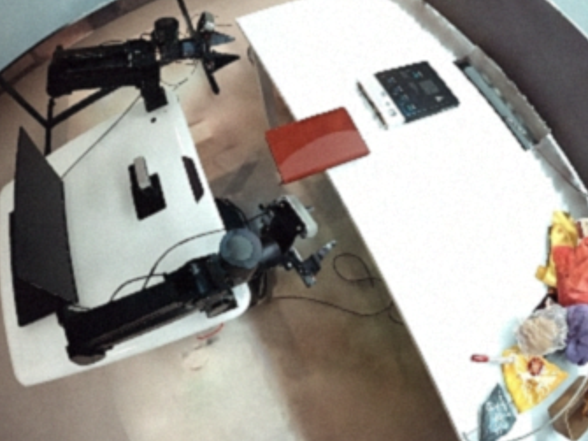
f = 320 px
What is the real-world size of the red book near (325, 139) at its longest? I'd say 21.8 cm.
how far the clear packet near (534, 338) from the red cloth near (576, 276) Just about 19.5 cm.
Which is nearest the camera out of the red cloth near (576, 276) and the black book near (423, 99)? The red cloth is closer.
